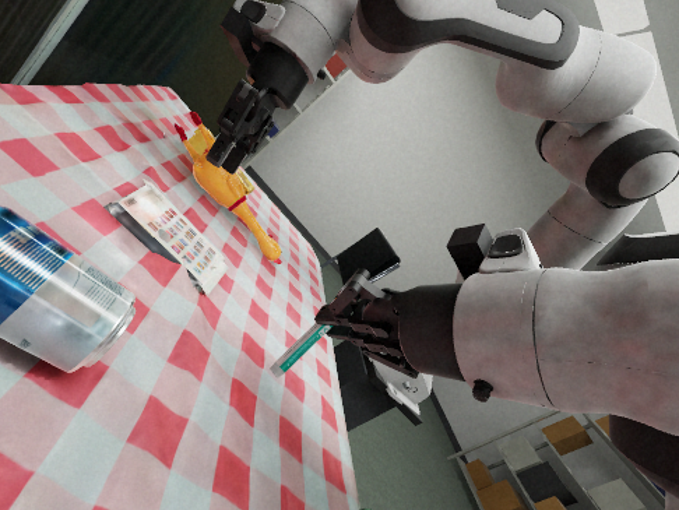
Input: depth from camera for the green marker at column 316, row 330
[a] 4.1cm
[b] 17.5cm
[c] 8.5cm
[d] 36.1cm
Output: d
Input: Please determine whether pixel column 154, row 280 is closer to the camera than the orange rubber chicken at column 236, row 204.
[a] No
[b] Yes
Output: b
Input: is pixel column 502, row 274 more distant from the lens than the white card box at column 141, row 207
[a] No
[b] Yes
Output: a
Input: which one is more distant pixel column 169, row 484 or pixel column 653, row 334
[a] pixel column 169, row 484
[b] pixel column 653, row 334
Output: a
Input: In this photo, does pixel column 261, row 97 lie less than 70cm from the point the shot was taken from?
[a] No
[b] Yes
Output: b
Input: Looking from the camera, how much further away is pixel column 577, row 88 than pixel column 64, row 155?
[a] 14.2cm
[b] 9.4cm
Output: a
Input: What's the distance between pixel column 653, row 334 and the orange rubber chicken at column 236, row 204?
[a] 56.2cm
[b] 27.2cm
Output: a
